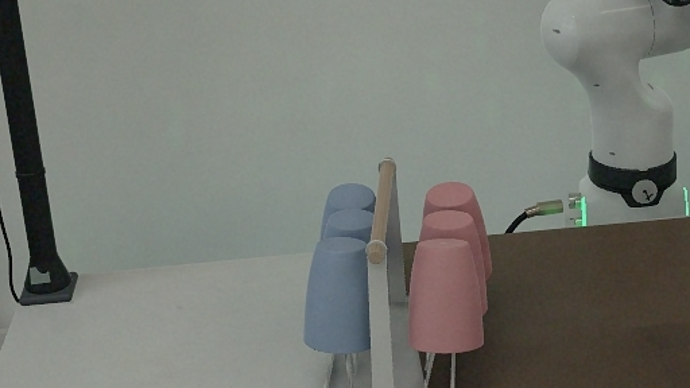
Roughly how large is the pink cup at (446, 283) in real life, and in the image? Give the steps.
Actual size ≈ 11.8 cm
Edge pixels: (446, 238), (446, 352)
Size in the image = 352 − 238 = 114 px
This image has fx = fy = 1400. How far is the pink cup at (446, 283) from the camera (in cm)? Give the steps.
Depth = focal length × actual size ÷ size in the image = 1400 × 11.8 ÷ 114 = 144.9 cm
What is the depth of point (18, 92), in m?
1.66
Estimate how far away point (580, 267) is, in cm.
170.4
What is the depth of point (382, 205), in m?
1.48
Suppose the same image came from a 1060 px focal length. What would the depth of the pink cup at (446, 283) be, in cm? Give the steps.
Depth = focal length × actual size ÷ size in the image = 1060 × 11.8 ÷ 114 = 109.7 cm
